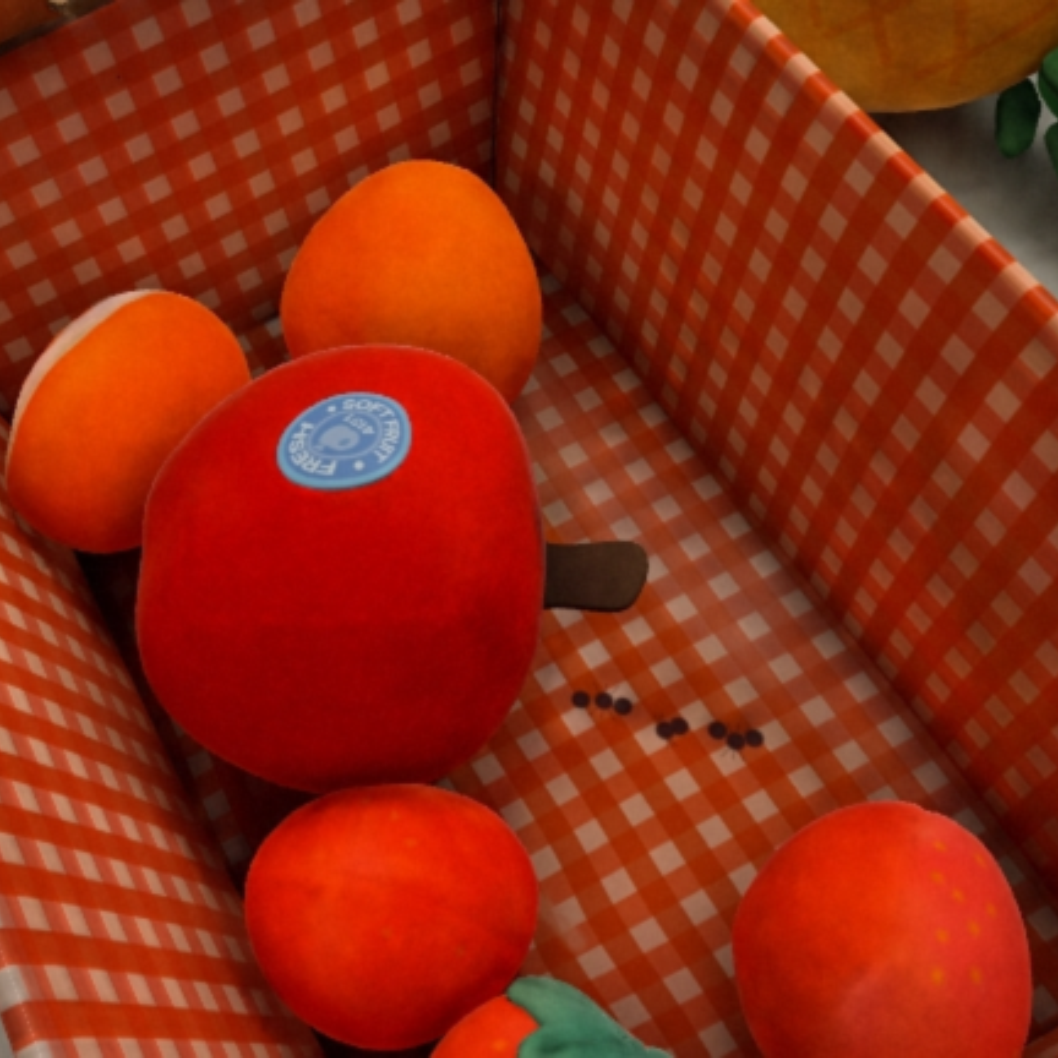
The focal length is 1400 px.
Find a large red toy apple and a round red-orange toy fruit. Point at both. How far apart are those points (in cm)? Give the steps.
Large red toy apple: pixel (344, 510), depth ≈ 22.5 cm
Round red-orange toy fruit: pixel (393, 902), depth ≈ 22.2 cm
Gap in the image plane ≈ 6.3 cm
Depth gap = 22.5 − 22.2 = 0.3 cm
Distance = √(gap in the image plane² + depth gap²) = √(6.3² + 0.3²) = 6.3 cm
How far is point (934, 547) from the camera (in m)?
0.245
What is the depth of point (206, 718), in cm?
23.6
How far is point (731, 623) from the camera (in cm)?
28.7
